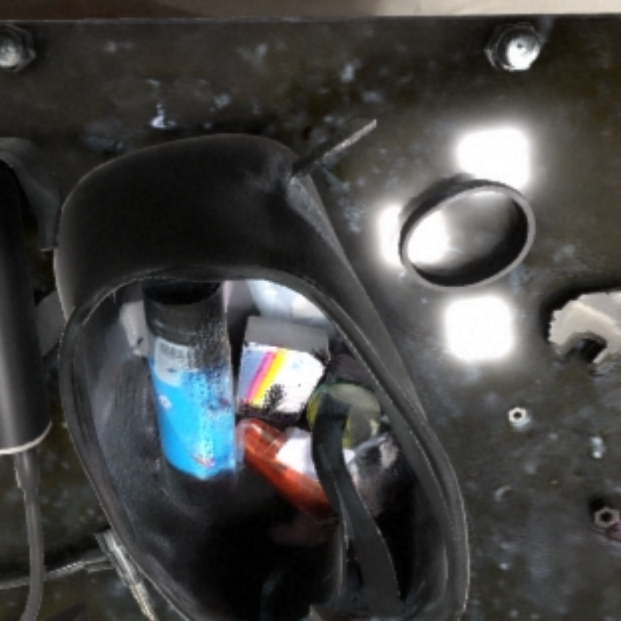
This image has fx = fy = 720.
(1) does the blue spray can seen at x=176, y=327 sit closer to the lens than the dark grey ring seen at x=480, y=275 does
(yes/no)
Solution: Yes.
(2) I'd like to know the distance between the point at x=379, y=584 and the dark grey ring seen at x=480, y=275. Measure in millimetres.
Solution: Approximately 145 millimetres.
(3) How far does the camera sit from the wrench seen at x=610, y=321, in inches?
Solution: 14.1 inches from the camera.
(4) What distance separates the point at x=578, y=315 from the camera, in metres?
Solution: Estimated at 0.356 metres.
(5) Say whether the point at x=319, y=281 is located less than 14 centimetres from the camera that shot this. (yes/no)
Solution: No.
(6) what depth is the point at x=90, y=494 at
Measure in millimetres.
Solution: It's about 403 millimetres away.
